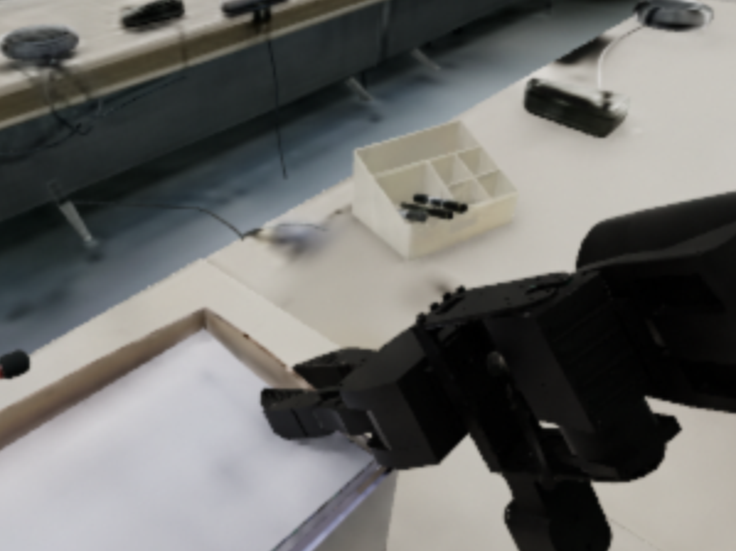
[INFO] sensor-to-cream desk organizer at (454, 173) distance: 106.3 centimetres
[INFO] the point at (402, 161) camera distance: 106.3 centimetres
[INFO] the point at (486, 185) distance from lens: 105.7 centimetres
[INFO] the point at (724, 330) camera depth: 27.0 centimetres
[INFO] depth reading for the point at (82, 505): 39.2 centimetres
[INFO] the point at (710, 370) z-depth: 29.8 centimetres
